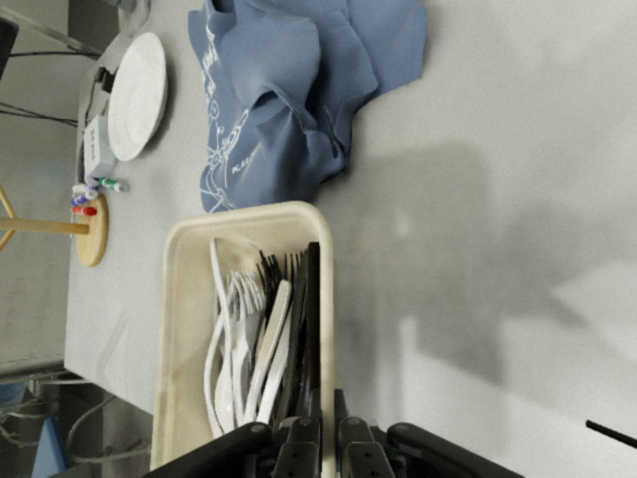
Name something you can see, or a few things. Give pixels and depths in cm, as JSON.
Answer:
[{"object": "wooden mug tree", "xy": [95, 232], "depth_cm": 64.8}, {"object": "black plastic fork", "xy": [299, 285], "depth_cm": 18.2}, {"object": "white plastic spoon", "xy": [226, 394], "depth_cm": 21.0}, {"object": "white plate", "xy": [149, 88], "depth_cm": 56.3}, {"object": "white plastic fork", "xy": [252, 320], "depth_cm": 21.0}]

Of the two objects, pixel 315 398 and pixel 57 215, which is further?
pixel 57 215

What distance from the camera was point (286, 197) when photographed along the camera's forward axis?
26.1cm

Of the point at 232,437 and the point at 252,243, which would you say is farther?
the point at 252,243

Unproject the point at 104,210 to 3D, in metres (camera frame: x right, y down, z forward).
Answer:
(-0.447, -0.059, 0.638)

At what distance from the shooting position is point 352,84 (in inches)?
11.24

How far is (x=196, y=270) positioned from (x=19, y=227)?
1.936 ft

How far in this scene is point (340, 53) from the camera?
29.6 cm

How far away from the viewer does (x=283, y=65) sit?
264 millimetres

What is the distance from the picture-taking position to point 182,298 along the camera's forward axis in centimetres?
23.2

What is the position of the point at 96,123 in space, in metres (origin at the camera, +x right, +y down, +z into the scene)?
(-0.465, -0.241, 0.641)

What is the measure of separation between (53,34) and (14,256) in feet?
2.950

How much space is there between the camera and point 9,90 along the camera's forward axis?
1.142 metres

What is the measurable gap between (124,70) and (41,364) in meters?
1.141

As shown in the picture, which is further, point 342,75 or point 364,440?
point 342,75

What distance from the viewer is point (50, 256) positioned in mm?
1188

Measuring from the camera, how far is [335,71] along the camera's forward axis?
29.5 cm

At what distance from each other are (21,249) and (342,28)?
1409mm
